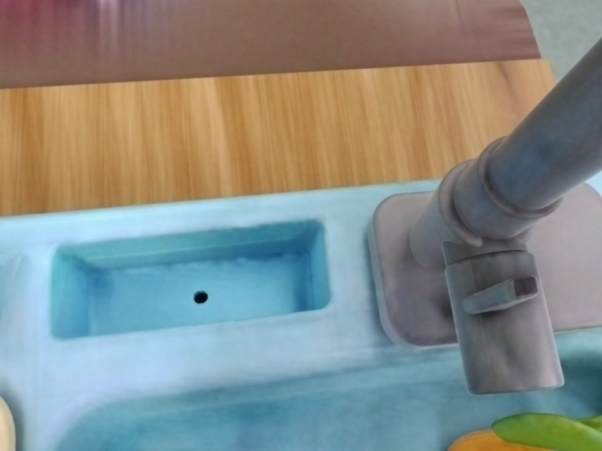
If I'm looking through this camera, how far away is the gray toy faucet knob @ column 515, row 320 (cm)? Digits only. 13.5
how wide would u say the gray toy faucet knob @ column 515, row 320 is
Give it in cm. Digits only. 2.4
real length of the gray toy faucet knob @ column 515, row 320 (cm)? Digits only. 3.5
